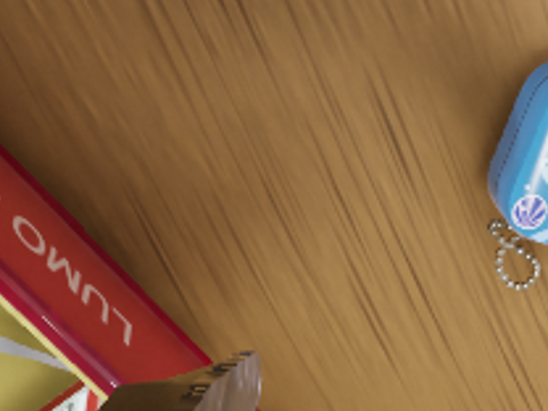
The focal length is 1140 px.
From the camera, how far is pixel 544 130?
24.4 cm

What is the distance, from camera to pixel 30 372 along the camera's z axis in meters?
0.278

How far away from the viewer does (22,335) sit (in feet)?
0.831

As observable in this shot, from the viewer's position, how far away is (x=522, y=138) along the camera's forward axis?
0.817 ft

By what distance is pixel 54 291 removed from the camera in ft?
0.763

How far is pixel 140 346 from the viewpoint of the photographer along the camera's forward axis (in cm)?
25.2

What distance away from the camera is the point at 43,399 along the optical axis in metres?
0.281

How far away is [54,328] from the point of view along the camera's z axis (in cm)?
21.8
